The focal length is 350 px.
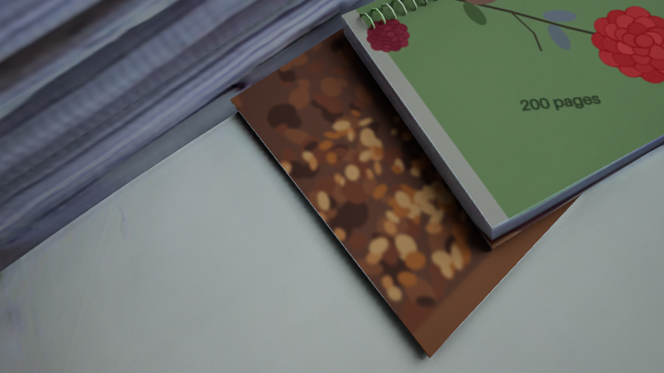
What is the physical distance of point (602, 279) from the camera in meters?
0.23

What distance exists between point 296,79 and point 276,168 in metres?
0.08

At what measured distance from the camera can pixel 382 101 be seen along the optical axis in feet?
0.93

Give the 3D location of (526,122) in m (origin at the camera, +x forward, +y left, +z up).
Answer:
(0.252, -0.139, 0.046)

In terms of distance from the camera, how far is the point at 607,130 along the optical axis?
24.8cm

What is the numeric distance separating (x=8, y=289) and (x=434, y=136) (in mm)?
323

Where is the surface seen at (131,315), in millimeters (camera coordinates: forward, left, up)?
(242, 138, -88)

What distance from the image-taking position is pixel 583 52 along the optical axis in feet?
0.89

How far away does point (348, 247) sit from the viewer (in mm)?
247

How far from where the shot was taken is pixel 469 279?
0.774 ft

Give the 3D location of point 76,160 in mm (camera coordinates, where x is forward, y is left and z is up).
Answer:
(260, 188, 19)

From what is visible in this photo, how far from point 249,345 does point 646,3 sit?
0.40 metres

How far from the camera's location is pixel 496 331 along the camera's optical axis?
0.23 meters

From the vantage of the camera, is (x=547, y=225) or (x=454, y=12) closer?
(x=547, y=225)

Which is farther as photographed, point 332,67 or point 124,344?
point 332,67

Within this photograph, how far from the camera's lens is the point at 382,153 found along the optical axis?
26.9cm

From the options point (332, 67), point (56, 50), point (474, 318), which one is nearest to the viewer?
point (56, 50)

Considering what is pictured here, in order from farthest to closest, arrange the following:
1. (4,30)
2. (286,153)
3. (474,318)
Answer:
1. (286,153)
2. (474,318)
3. (4,30)

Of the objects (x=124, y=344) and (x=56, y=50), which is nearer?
(x=56, y=50)

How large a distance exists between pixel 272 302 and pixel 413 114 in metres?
0.17

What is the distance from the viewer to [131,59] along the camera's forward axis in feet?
0.75

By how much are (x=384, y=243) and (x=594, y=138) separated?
0.16 metres

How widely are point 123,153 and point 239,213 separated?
110 mm
